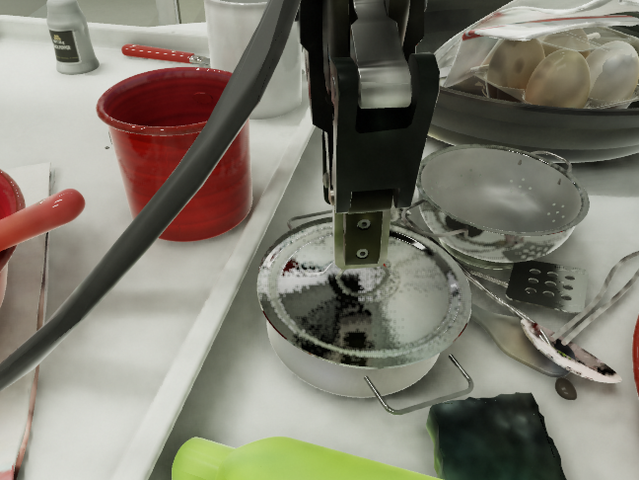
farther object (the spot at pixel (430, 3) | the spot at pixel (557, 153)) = the spot at pixel (430, 3)
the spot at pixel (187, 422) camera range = 23.4 centimetres
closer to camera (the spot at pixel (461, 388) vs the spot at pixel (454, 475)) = the spot at pixel (454, 475)
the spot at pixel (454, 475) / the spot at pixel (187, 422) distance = 11.2 centimetres
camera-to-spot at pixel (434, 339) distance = 22.3 centimetres
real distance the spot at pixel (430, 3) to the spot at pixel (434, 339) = 47.3 centimetres
